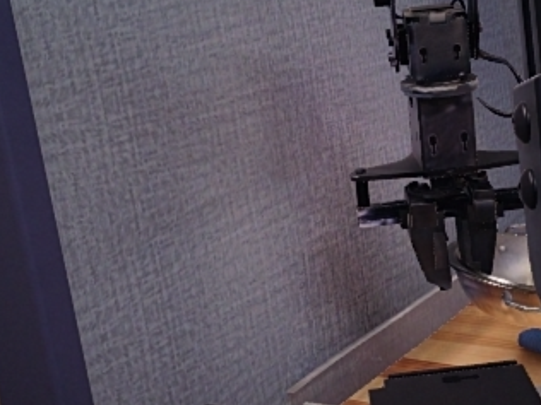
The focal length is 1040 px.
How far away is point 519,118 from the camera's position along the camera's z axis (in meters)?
0.21

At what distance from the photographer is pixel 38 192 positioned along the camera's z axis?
0.43 meters

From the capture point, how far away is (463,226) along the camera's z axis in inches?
20.63

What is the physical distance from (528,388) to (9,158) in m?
0.27

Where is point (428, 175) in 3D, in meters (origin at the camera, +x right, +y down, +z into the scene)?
(0.079, -0.014, 0.516)

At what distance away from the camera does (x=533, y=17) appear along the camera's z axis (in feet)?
0.69

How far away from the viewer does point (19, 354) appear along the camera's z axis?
0.45 meters

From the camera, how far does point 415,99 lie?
514 mm

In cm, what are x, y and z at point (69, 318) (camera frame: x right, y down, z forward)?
(-8.3, 4.8, 44.6)

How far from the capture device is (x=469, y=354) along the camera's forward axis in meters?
0.60

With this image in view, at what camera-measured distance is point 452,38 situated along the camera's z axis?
1.633 ft

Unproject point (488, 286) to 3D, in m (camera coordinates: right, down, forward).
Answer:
(0.109, 0.042, 0.513)

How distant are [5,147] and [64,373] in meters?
0.10

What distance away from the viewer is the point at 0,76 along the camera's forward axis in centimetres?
41.8
